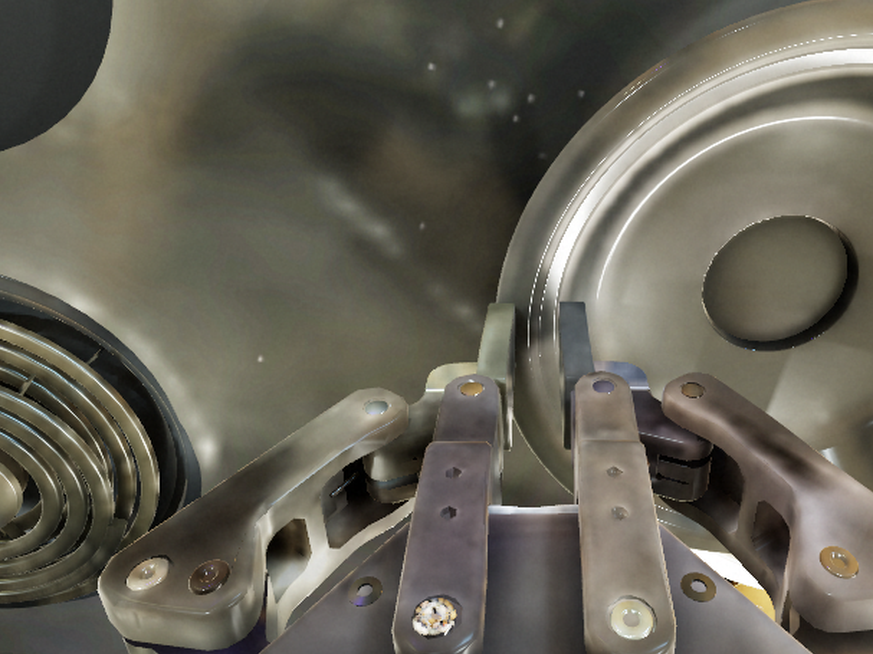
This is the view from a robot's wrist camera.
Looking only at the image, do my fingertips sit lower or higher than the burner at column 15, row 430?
higher

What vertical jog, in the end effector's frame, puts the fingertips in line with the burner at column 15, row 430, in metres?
down by 0.105

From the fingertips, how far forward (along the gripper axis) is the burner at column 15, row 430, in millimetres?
87

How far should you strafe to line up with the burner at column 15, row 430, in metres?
left by 0.241

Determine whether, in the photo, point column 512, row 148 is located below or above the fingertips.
above

